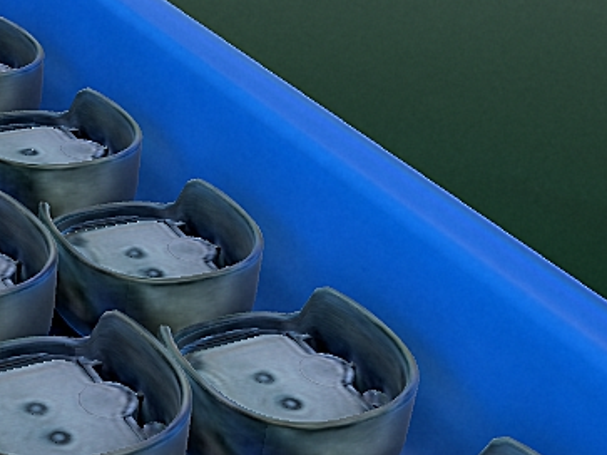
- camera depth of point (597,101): 38.3cm
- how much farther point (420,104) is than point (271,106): 18.8cm
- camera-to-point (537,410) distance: 14.0cm
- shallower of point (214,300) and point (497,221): point (214,300)
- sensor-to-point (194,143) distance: 18.5cm
